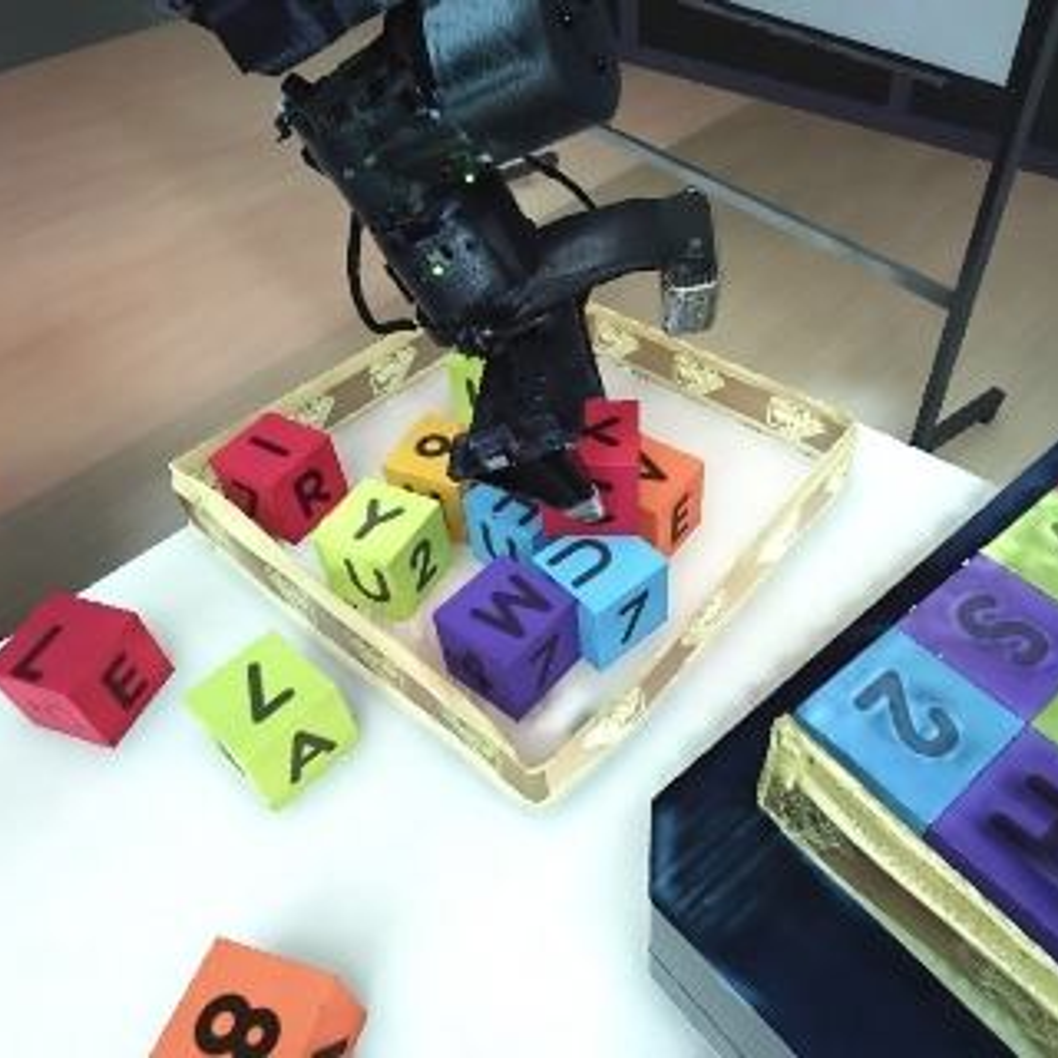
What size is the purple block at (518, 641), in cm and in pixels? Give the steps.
True span ≈ 6.9 cm
Opposite edges: (462, 585), (558, 681)
Apparent span = √((558 − 462)² + (681 − 585)²) = 136 px
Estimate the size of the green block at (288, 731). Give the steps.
True span ≈ 6.8 cm
Opposite edges: (228, 662), (323, 771)
Apparent span = √((323 − 228)² + (771 − 662)²) = 145 px
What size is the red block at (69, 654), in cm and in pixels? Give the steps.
True span ≈ 7.0 cm
Opposite edges: (30, 618), (138, 717)
Apparent span = √((138 − 30)² + (717 − 618)²) = 147 px
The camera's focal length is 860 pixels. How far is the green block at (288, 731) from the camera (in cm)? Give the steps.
Depth = focal length × true span / apparent span = 860 × 6.8 / 145 = 40.3 cm
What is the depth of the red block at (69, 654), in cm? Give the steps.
Depth = focal length × true span / apparent span = 860 × 7.0 / 147 = 41.0 cm
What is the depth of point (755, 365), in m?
1.86
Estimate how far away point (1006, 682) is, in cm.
27.3
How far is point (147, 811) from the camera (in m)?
0.41
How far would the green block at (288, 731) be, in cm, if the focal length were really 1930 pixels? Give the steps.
Depth = focal length × true span / apparent span = 1930 × 6.8 / 145 = 90.5 cm
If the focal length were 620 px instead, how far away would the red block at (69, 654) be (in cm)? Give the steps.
Depth = focal length × true span / apparent span = 620 × 7.0 / 147 = 29.5 cm
